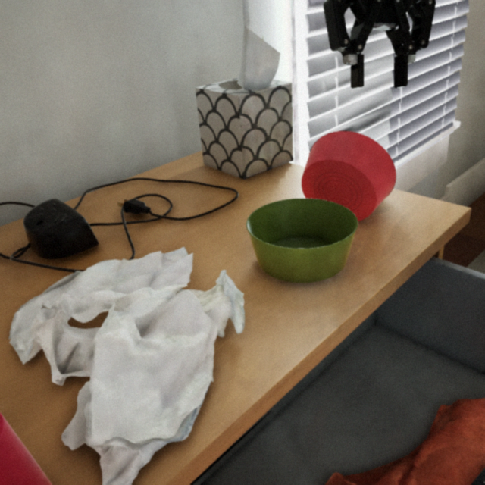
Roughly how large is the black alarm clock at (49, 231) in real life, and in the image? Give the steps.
Actual size: about 7.7 cm
Edges: (28, 240), (84, 218)
Apparent size = sqrt((84 - 28)^2 + (240 - 218)^2) = 60 px
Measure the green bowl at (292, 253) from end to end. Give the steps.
Actual size: about 10.4 cm
Edges: (251, 240), (352, 240)
Apparent size = 352 - 251 = 101 px
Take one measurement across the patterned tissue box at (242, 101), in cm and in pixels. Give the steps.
Actual size: about 15.5 cm
Edges: (197, 107), (292, 96)
Apparent size = sqrt((292 - 197)^2 + (107 - 96)^2) = 96 px
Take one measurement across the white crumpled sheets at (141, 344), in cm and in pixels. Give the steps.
Actual size: about 16.0 cm
Edges: (78, 393), (228, 277)
Apparent size = sqrt((228 - 78)^2 + (393 - 277)^2) = 190 px
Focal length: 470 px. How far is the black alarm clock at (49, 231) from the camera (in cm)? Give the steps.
Depth = focal length * actual size / apparent size = 470 * 7.7 / 60 = 60.3 cm
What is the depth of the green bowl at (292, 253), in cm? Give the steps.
Depth = focal length * actual size / apparent size = 470 * 10.4 / 101 = 48.4 cm
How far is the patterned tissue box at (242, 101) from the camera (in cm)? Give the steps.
Depth = focal length * actual size / apparent size = 470 * 15.5 / 96 = 75.9 cm
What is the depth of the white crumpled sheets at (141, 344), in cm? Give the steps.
Depth = focal length * actual size / apparent size = 470 * 16.0 / 190 = 39.6 cm
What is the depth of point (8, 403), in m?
0.376
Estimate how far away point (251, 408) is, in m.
0.358
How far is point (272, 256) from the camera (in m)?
0.481
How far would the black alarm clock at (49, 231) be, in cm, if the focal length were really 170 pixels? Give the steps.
Depth = focal length * actual size / apparent size = 170 * 7.7 / 60 = 21.8 cm
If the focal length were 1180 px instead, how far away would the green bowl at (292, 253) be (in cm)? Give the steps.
Depth = focal length * actual size / apparent size = 1180 * 10.4 / 101 = 121.5 cm
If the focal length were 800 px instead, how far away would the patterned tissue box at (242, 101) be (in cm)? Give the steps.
Depth = focal length * actual size / apparent size = 800 * 15.5 / 96 = 129.2 cm
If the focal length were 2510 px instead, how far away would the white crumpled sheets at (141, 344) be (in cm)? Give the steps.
Depth = focal length * actual size / apparent size = 2510 * 16.0 / 190 = 211.4 cm
